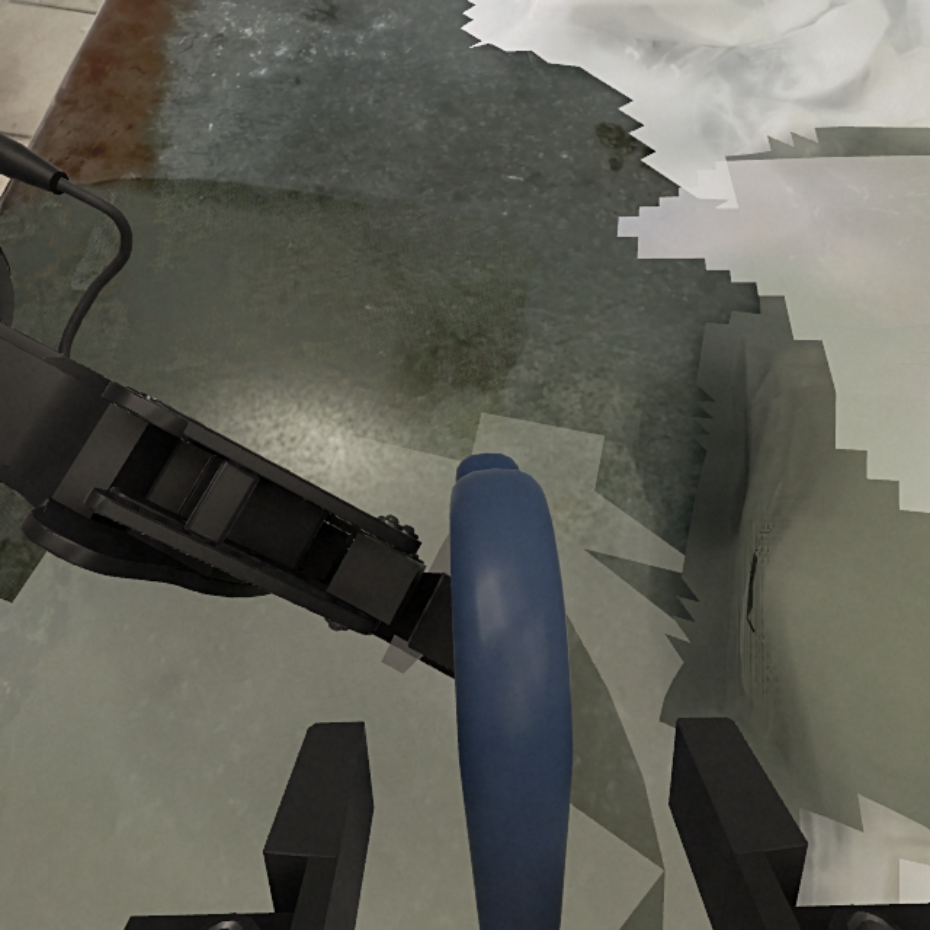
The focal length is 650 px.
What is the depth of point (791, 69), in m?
0.401
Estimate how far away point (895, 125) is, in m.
0.376
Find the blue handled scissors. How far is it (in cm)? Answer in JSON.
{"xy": [500, 606], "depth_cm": 7.1}
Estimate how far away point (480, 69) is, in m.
0.425
